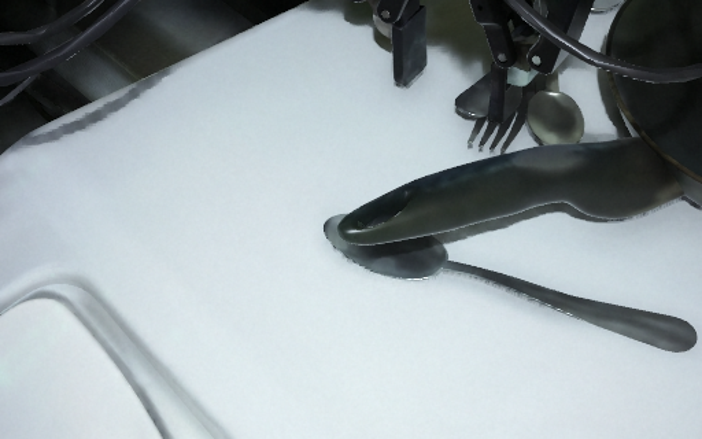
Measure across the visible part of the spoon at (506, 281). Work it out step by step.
Actual span ~ 17.1 cm
Edge pixels: (323, 233), (696, 332)
Apparent span = sqrt((696 - 323)**2 + (332 - 233)**2) = 386 px
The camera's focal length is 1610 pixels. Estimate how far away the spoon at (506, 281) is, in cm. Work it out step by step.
Depth = focal length * actual span / apparent span = 1610 * 17.1 / 386 = 71.3 cm
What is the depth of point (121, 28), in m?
2.100
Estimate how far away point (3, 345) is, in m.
0.740
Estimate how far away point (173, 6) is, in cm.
213.1
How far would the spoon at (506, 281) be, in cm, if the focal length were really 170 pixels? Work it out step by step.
Depth = focal length * actual span / apparent span = 170 * 17.1 / 386 = 7.5 cm
